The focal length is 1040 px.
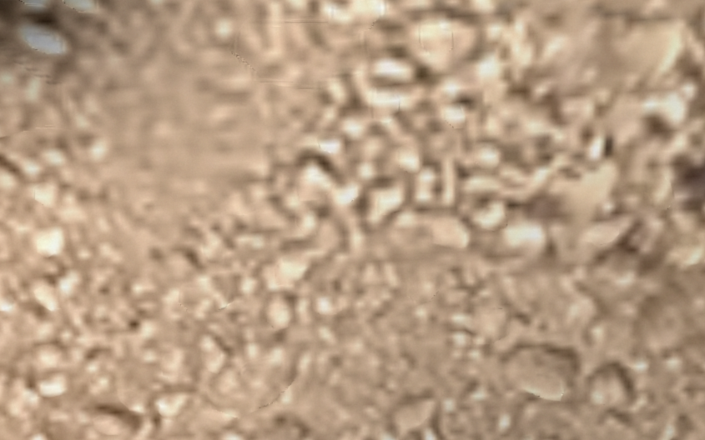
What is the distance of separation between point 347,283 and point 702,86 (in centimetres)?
5.4

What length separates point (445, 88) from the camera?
13.3 centimetres

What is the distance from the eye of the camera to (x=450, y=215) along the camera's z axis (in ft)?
0.46

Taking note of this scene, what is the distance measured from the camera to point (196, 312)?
0.476 ft

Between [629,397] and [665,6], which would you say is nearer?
[665,6]

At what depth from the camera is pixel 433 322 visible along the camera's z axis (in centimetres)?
14.7

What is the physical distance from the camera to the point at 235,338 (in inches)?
5.78

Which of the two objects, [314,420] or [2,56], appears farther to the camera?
[314,420]

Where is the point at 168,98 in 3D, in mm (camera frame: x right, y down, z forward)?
(-24, -16, 133)

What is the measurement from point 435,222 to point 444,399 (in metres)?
0.03

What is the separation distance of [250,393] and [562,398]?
44mm

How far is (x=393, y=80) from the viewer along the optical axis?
133mm

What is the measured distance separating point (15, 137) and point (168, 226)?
0.075 ft

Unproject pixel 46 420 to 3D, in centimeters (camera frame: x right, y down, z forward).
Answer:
(-4.4, 2.9, 15.0)

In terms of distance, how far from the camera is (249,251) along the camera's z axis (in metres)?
0.14

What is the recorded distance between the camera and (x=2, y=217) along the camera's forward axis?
138mm

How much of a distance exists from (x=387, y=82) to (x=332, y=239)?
0.077 ft

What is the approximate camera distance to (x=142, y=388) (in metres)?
0.15

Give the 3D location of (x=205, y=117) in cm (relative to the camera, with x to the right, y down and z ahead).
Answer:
(-1.9, -1.3, 13.4)

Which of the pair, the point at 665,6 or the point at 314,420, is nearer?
the point at 665,6
